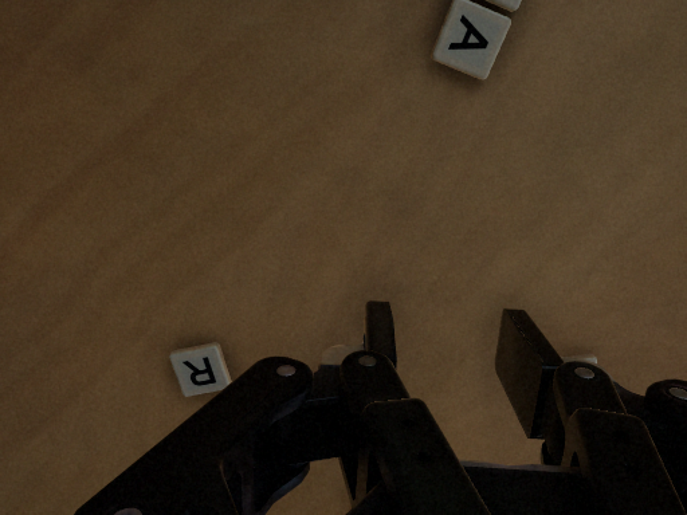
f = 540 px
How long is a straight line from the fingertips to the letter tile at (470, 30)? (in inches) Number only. 3.6
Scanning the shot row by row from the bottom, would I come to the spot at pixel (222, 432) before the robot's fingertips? yes
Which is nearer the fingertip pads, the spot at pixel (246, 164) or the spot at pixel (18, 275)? spot at pixel (246, 164)
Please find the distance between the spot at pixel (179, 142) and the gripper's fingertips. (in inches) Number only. 4.1
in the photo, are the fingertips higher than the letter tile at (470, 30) no
